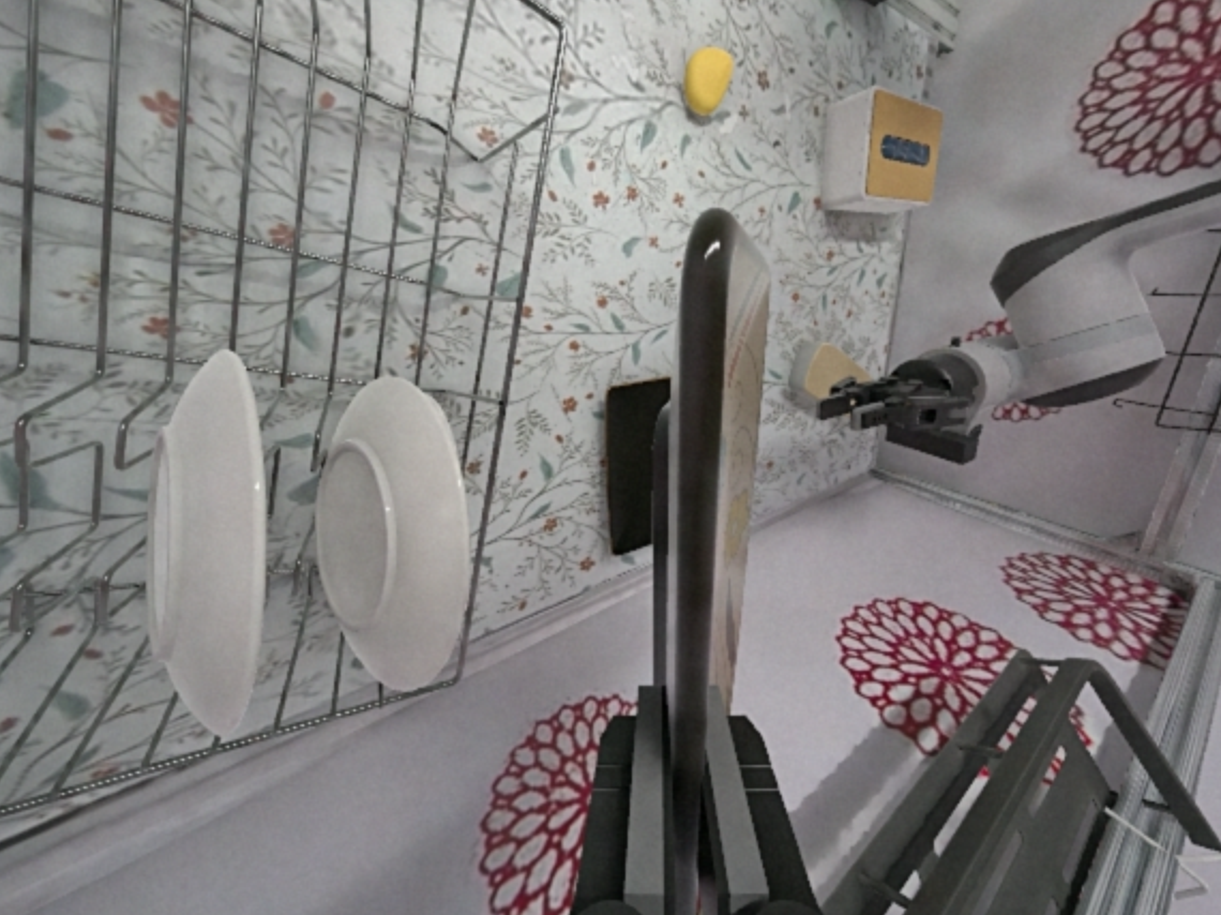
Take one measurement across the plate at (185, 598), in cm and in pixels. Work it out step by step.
Physical size ≈ 16.9 cm
Edges: (205, 362), (205, 728)
Size in the image = 728 - 362 = 366 px
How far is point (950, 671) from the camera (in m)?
0.422
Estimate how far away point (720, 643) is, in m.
0.202
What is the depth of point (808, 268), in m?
0.563
